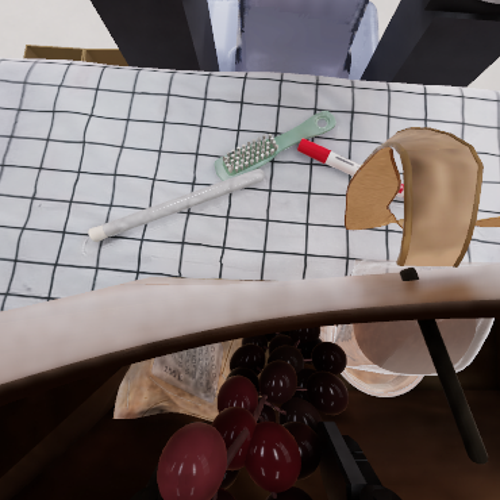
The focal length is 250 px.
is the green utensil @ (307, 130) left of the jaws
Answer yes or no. No
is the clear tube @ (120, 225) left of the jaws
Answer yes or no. Yes
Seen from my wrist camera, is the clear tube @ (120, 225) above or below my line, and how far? On the wrist cam picture, the clear tube @ (120, 225) is away from where the fingers aim, vertically, by 12.9 cm up.
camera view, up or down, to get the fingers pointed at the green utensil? Pointing the TCP at the green utensil means moving it in the image up.
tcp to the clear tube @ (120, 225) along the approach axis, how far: Along where the gripper points, the separation between its tips and the clear tube @ (120, 225) is 15.9 cm.
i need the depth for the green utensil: The z-distance from the camera to the green utensil is 31.8 cm.
